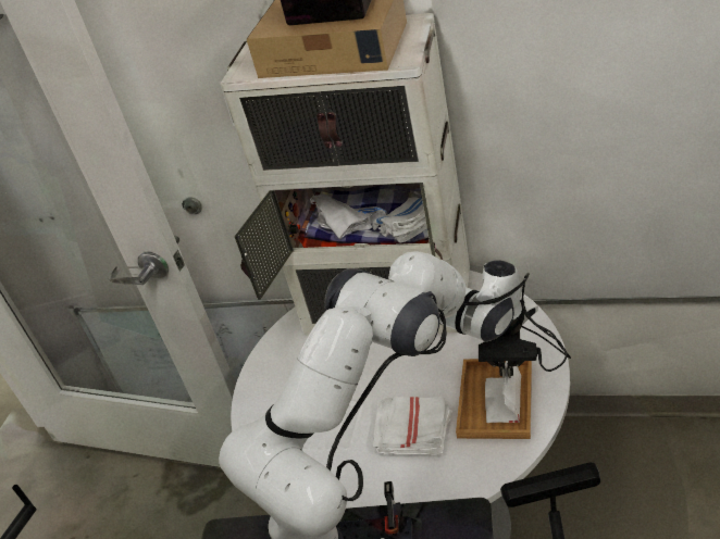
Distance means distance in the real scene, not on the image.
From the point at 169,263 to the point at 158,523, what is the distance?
3.530 feet

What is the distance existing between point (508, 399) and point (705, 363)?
3.335ft

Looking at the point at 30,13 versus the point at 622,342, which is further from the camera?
the point at 622,342

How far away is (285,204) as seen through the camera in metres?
2.143

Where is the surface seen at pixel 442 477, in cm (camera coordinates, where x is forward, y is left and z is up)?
(189.7, -19.5, -49.1)

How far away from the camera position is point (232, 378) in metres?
2.641

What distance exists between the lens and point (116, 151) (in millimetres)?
2073

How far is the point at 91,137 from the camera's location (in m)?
2.068

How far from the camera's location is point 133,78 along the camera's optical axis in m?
2.265

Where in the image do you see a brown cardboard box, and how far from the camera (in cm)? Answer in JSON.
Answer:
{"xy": [272, 48], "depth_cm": 177.7}

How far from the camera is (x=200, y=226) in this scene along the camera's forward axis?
2.588m

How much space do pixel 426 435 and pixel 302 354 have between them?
0.720m

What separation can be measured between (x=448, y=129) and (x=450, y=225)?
25.0 centimetres

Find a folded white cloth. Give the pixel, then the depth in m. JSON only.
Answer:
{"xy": [504, 397], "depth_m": 2.020}

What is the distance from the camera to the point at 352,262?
7.025 ft

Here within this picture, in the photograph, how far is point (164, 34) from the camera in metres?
2.152

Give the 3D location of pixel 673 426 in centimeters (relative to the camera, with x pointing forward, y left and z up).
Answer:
(273.7, -109.5, -54.9)

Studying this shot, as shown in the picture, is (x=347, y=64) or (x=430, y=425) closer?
(x=347, y=64)

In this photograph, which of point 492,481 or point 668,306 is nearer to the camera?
point 492,481
